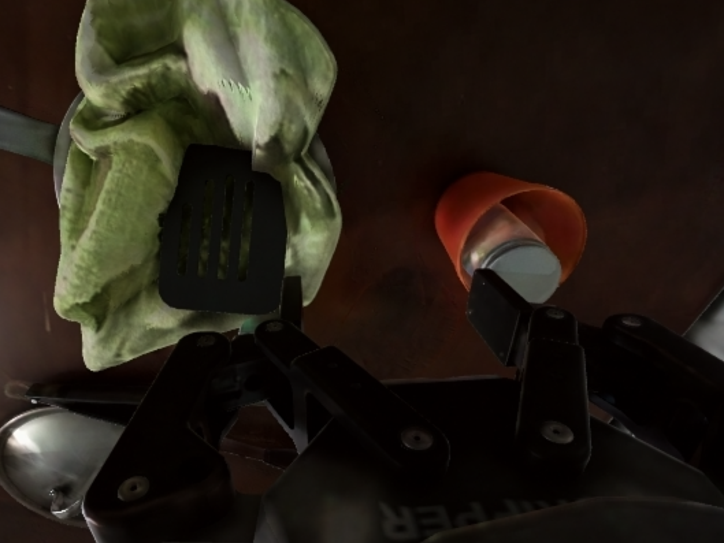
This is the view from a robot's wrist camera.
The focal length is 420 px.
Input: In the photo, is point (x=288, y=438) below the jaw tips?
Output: yes
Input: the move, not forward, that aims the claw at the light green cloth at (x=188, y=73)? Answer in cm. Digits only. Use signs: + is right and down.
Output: [-8.2, -7.6]
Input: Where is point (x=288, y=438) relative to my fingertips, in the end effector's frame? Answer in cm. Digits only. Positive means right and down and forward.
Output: [-5.2, 25.5, 17.0]
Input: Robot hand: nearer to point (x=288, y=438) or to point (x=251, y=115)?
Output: point (x=251, y=115)
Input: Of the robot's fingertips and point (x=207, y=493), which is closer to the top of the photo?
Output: the robot's fingertips
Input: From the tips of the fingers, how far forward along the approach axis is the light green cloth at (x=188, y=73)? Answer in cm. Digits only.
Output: 7.0
